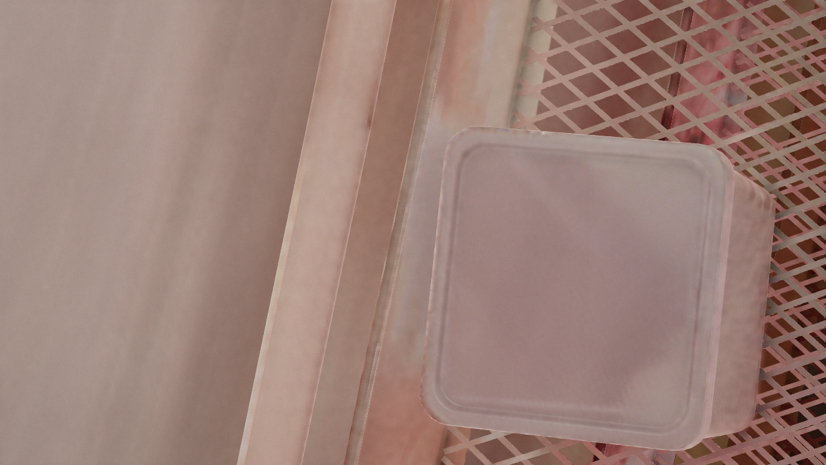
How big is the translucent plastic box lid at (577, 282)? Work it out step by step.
Real size: about 10.0 cm
Edge pixels: (561, 438), (593, 135)
Size in pixels = sqrt((593 - 561)^2 + (438 - 135)^2) = 305 px
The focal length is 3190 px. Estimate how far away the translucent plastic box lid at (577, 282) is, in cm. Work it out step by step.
Distance from the camera = focal length * real size / size in pixels = 3190 * 10.0 / 305 = 104.6 cm
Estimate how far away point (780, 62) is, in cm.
112.9
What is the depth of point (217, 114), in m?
1.030
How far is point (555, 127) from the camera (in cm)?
136.1
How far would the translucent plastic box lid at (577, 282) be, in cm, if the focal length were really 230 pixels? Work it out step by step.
Distance from the camera = focal length * real size / size in pixels = 230 * 10.0 / 305 = 7.5 cm
